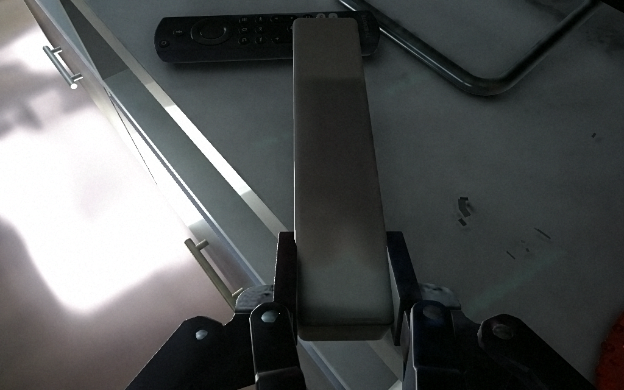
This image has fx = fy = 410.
Is it the case that pixel (496, 144) lies farther from the camera than pixel (382, 230)? True or false?
True.
How much deeper does pixel (563, 183) sit in the image than the long grey box at (345, 212)? Reply in plain English.
Behind the long grey box at (345, 212), at a greater camera distance, sits pixel (563, 183), by 3.4 in.
How far is pixel (525, 198) from where the picture was taken? Reply in plain English.
The estimated depth of pixel (525, 198) from the camera is 9.3 in.
depth from camera for pixel (617, 277)
Reply in plain English.
Pixel (617, 277) has a depth from the camera of 8.4 in.
how far away is pixel (525, 198) from the long grey box at (345, 212)
Reply in plain English.
The Euclidean distance from the long grey box at (345, 212) to pixel (525, 198) measures 5.4 in.
Pixel (493, 325) vs pixel (568, 17), which is nearer the lens? Reply in plain English.
Looking at pixel (493, 325) and pixel (568, 17), what sits nearer the lens is pixel (493, 325).
Can you estimate how far pixel (617, 277) is from pixel (382, 230)? Reply in plain English.
Going straight from pixel (382, 230) to pixel (617, 277) covers 5.8 in.
